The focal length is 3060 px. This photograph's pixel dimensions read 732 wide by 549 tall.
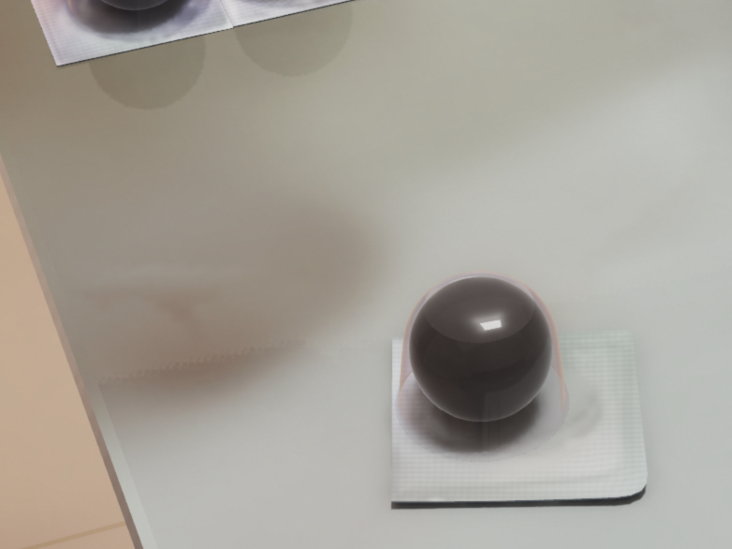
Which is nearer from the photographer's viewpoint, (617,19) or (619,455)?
(619,455)

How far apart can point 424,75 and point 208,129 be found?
4.0 centimetres

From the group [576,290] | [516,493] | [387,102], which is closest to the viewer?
[516,493]

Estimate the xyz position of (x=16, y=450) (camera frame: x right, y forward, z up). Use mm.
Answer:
(-125, 1096, -63)

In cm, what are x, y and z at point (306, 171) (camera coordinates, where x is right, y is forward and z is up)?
(-1.0, 52.7, 1.8)

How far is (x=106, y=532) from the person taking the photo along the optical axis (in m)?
1.061

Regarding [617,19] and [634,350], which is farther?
[617,19]

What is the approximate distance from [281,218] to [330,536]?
0.077 meters

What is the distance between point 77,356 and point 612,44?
120mm

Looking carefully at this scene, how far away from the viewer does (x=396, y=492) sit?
0.463 meters

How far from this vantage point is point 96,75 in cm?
55.2

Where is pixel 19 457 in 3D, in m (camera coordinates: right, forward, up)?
(-0.124, 1.092, -0.065)

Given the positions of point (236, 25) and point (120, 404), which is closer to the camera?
point (120, 404)

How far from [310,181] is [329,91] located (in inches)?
1.01

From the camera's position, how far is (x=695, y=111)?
21.02 inches

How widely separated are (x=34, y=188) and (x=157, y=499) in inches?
3.23

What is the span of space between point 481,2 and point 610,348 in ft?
0.328

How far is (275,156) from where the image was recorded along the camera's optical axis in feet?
1.741

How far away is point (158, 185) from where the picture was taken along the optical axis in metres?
0.526

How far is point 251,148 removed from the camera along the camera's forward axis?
53.3 centimetres

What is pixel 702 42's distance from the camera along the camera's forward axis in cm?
54.9

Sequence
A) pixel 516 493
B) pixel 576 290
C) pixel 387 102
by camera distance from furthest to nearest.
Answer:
pixel 387 102
pixel 576 290
pixel 516 493

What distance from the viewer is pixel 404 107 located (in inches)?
21.24
